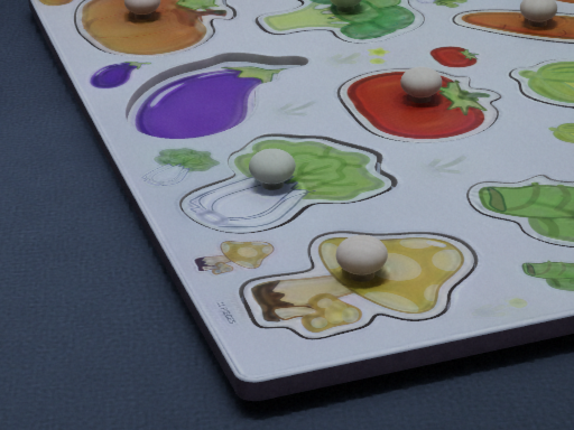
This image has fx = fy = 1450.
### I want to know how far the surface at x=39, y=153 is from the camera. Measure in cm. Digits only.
47.4

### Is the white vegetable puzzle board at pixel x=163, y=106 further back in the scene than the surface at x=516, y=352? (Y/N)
Y.

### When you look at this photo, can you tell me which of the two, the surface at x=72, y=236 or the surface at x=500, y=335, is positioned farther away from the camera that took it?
surface at x=72, y=236

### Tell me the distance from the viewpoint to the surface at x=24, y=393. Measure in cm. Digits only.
35.5

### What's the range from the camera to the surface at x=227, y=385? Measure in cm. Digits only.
35.6

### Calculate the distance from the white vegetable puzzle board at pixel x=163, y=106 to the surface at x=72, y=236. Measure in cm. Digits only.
8.6

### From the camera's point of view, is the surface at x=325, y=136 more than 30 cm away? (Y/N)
Y.

